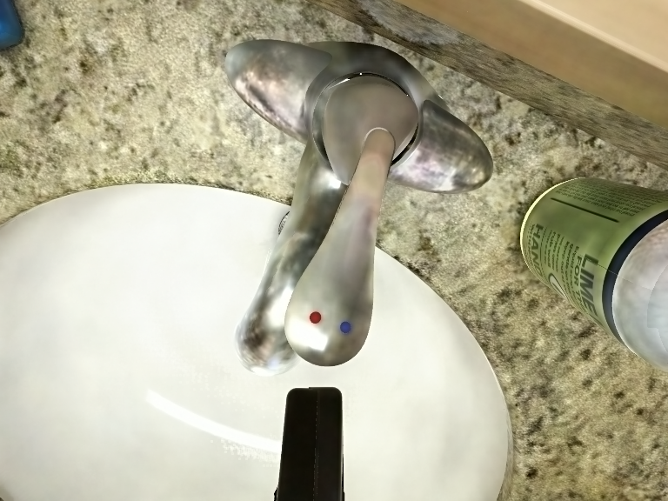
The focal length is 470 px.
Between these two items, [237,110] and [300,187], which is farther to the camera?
[237,110]

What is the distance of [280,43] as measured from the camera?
24.9 centimetres

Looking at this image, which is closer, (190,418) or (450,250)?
(450,250)

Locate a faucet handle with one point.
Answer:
(337, 310)

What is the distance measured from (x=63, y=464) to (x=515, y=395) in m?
0.381

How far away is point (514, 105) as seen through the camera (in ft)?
0.873

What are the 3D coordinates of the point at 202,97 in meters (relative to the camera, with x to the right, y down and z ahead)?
(-0.075, -0.087, 0.267)

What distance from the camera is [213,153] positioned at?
0.275m

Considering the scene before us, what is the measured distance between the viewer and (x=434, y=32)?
8.07 inches

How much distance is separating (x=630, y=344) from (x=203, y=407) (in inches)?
15.62

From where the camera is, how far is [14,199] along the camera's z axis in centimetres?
28.3

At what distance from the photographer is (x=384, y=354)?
1.516 feet

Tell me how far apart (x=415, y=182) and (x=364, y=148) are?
11.4 centimetres

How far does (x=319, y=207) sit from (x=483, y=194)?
0.377 feet

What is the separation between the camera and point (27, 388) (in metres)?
0.400

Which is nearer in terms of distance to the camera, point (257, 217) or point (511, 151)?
point (511, 151)

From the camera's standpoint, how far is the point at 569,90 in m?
0.202

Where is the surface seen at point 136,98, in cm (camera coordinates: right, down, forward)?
(-11.3, -8.7, 26.7)
